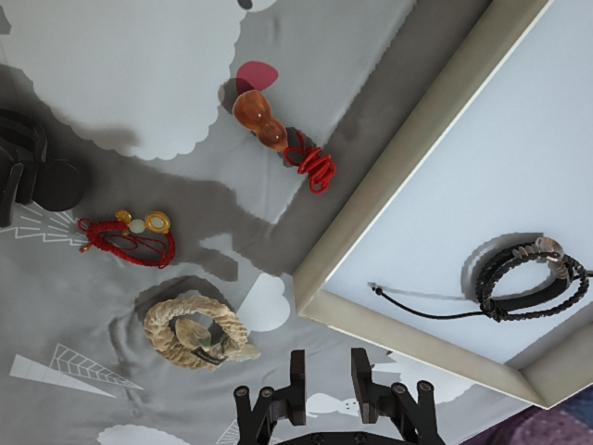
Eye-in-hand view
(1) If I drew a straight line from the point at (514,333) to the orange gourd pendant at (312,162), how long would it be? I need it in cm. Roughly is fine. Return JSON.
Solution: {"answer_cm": 23}
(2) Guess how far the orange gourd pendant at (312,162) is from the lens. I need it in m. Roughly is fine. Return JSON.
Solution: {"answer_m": 0.15}
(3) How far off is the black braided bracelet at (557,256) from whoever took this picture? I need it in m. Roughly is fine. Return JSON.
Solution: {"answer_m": 0.18}
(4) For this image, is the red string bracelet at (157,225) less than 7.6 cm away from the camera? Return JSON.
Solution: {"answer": false}
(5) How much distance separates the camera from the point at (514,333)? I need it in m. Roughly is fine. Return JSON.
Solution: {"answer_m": 0.24}
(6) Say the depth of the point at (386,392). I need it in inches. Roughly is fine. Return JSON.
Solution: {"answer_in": 5}
